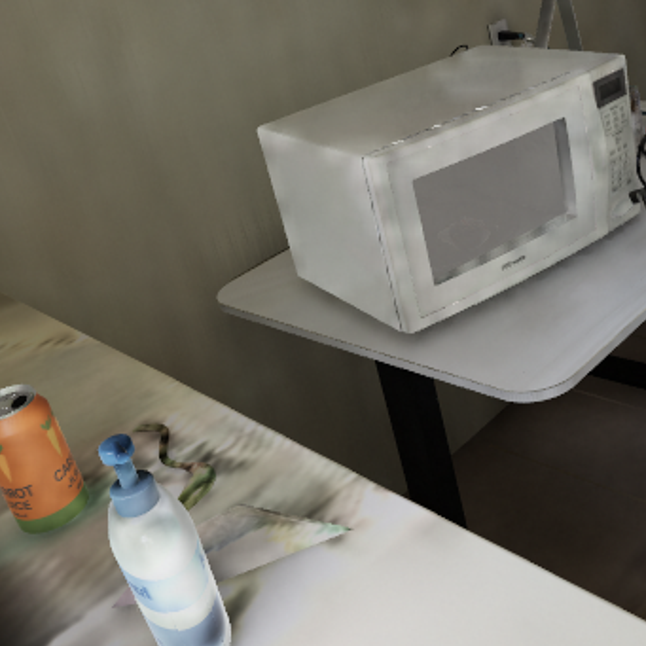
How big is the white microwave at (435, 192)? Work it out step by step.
Actual span ~ 63.6 cm
Endpoints: (290, 246), (632, 121)
Apparent span = sqrt((632 - 290)**2 + (246 - 121)**2) = 364 px
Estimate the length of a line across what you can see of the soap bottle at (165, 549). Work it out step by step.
Actual span ~ 5.4 cm
Endpoints: (121, 569), (198, 535)
Apparent span = sqrt((198 - 121)**2 + (569 - 535)**2) = 84 px
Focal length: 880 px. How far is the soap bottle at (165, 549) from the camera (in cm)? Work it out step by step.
Depth = focal length * actual span / apparent span = 880 * 5.4 / 84 = 56.6 cm
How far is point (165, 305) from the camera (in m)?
1.69
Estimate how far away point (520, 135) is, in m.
1.37
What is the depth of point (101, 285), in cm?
160.1
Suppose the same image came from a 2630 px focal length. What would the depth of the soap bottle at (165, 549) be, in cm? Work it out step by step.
Depth = focal length * actual span / apparent span = 2630 * 5.4 / 84 = 169.1 cm
